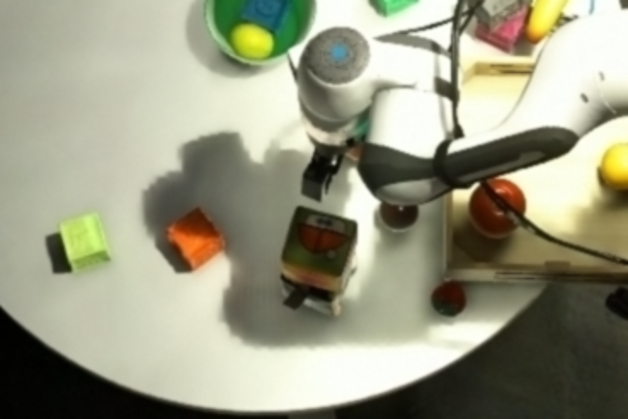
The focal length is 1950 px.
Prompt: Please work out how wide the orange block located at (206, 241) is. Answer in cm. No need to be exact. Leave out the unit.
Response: 6

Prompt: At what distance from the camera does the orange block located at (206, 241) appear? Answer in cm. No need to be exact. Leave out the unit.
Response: 257

